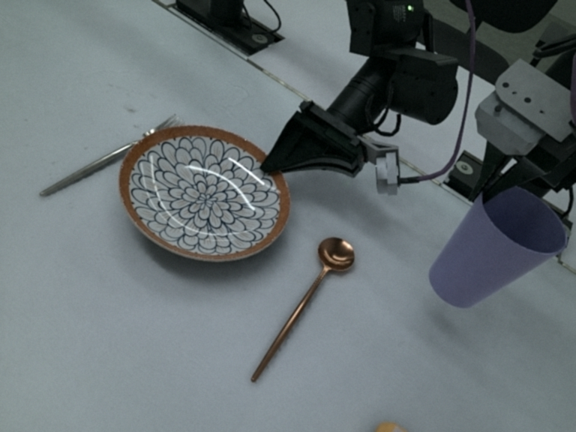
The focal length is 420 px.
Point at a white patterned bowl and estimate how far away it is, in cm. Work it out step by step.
Position in the image: (185, 176)
Opposite edges: (120, 165), (287, 220)
Apparent span = sqrt((287 - 120)^2 + (220 - 165)^2) = 176 px
Actual span: about 19.8 cm
Depth = focal length * actual span / apparent span = 420 * 19.8 / 176 = 47.2 cm
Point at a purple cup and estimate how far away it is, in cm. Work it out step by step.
Position in the image: (513, 233)
Opposite edges: (429, 278), (547, 204)
Apparent span = sqrt((547 - 429)^2 + (278 - 204)^2) = 139 px
Actual span: about 13.6 cm
Depth = focal length * actual span / apparent span = 420 * 13.6 / 139 = 41.1 cm
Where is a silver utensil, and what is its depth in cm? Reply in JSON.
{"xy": [86, 171], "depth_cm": 50.8}
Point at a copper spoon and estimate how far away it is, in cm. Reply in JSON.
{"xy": [337, 253], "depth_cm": 53.4}
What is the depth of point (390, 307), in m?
0.506
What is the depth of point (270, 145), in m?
0.636
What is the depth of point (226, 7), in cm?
76.5
